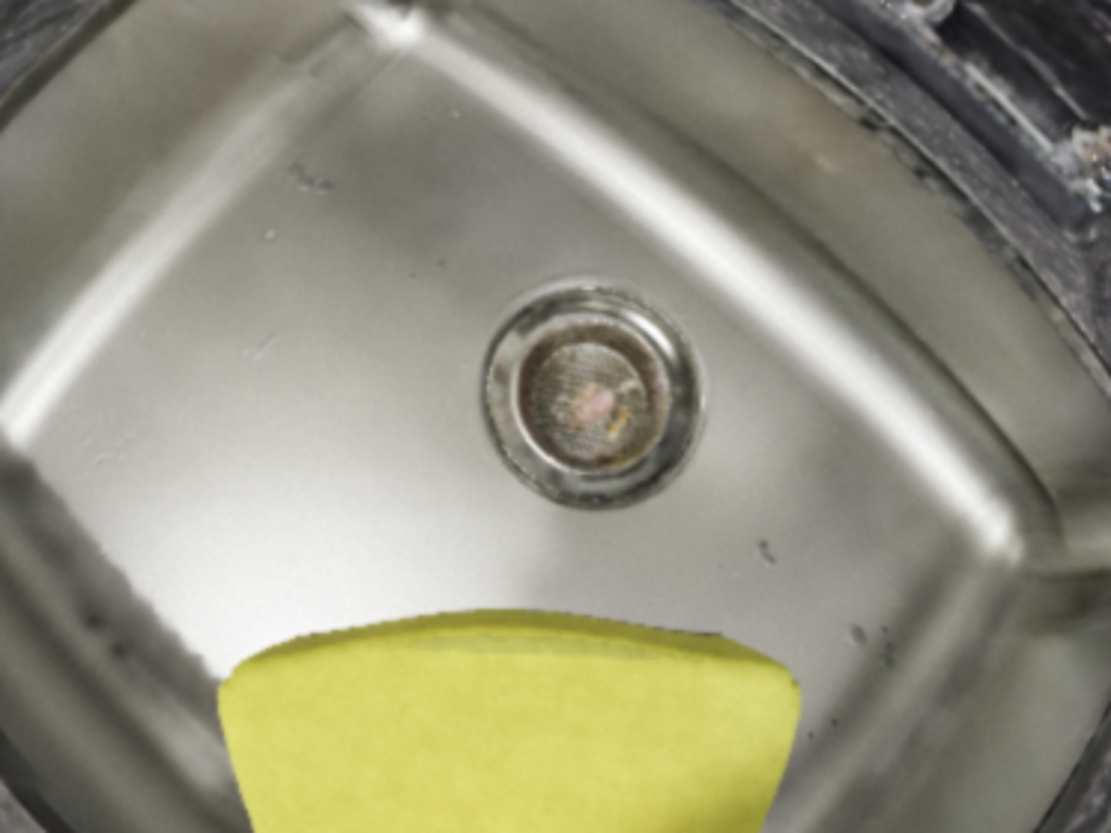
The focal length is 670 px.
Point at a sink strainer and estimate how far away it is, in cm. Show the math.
Pixel: (613, 353)
Edge pixels: (513, 321), (667, 474)
Apparent span = √((667 - 513)² + (474 - 321)²) = 217 px
Physical span ≈ 11.0 cm
Distance from the camera = focal length · physical span / apparent span = 670 · 11.0 / 217 = 34.0 cm
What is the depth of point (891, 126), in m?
0.200
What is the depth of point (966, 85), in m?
0.183
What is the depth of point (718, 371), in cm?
33.5
